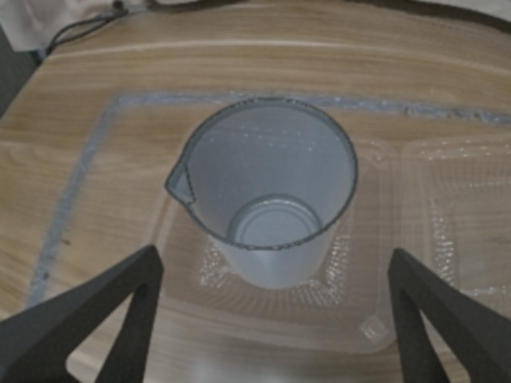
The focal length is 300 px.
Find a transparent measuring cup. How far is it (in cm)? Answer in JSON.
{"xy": [300, 147], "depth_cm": 16.0}
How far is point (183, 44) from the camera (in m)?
0.335
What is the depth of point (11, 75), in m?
1.145
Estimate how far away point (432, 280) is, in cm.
7.5
